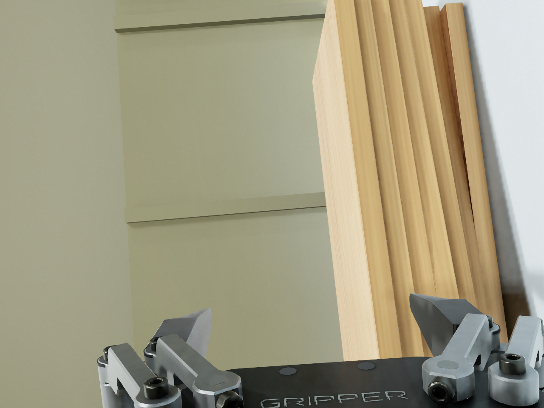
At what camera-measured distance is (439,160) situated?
11.68 inches

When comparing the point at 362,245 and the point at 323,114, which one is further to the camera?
the point at 323,114

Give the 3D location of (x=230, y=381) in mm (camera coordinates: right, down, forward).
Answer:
(-9, 40, 119)

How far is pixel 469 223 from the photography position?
32.9cm

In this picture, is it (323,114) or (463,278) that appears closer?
(463,278)

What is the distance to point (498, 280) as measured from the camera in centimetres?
32.5

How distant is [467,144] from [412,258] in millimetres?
102

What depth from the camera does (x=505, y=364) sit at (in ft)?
0.37

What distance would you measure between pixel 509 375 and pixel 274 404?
0.05m

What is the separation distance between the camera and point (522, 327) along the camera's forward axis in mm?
137

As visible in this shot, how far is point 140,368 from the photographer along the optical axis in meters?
0.13

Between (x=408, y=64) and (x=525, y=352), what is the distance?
0.717 feet

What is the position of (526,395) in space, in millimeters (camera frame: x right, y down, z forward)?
(53, 40, 110)

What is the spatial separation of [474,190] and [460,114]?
49 millimetres

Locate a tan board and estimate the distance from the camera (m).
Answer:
[477, 176], 0.332 m

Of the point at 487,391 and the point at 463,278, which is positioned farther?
the point at 463,278

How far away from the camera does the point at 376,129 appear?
0.29m

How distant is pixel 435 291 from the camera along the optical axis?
27.0 centimetres
